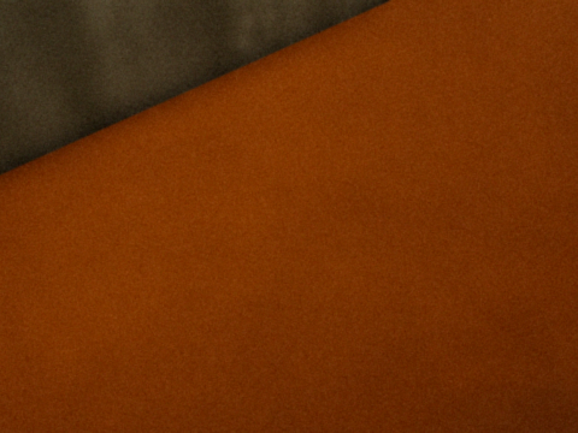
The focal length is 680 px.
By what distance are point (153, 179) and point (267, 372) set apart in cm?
5.4

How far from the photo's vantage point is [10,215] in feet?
0.466

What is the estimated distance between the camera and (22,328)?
0.125m

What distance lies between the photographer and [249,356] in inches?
4.91

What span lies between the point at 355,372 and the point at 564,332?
0.043 metres

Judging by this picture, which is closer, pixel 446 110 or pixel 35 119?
pixel 35 119

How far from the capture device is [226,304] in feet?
0.432

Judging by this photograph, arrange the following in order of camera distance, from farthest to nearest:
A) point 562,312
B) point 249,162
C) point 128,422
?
point 249,162 → point 562,312 → point 128,422

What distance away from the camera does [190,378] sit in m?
0.121

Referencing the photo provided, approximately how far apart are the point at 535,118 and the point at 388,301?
7.5 centimetres

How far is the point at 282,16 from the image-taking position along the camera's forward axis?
0.182 metres

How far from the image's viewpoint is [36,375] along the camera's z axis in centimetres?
11.9

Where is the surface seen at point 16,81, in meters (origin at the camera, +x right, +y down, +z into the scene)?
(-0.056, -0.028, 0.139)

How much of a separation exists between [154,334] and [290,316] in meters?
0.026

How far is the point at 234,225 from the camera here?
0.477 ft

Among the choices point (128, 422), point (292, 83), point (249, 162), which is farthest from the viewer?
point (292, 83)

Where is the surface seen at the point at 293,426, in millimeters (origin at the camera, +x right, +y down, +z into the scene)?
(1, 36, 116)

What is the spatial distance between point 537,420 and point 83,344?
82 millimetres

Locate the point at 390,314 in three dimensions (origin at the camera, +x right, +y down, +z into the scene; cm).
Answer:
(2.0, 1.9, 13.3)

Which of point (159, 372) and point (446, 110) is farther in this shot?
point (446, 110)

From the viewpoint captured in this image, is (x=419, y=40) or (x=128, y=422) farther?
(x=419, y=40)

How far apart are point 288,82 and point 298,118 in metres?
0.015

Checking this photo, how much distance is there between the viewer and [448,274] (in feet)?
0.463
